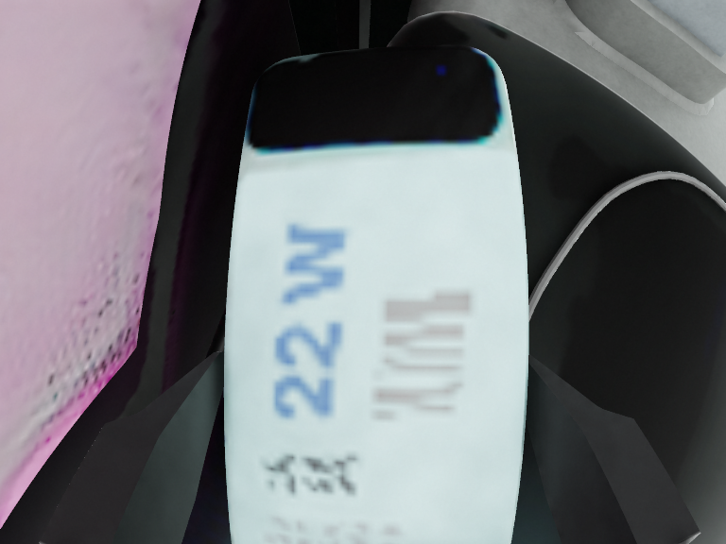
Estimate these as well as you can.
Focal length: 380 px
In the approach direction, what's the distance between the fingertips and the cable?

Still 54 mm.

Sideways, where's the cable compared to the fingertips?

Roughly 111 mm right for the cable.

